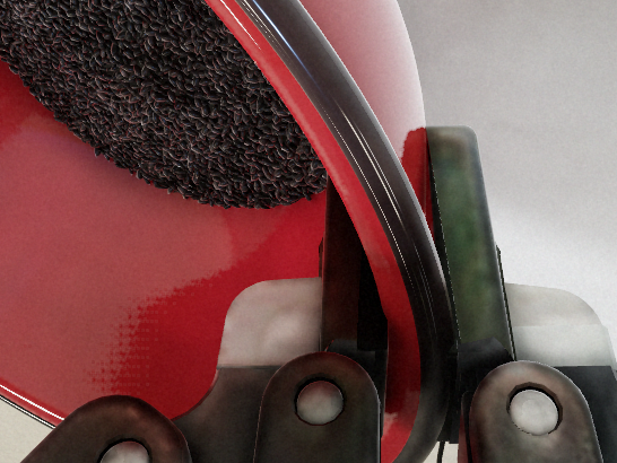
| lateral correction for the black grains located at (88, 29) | Left |
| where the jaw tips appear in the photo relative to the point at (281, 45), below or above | Below |
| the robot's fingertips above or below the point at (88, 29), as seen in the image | Below |
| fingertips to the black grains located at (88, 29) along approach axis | 4.5 cm |
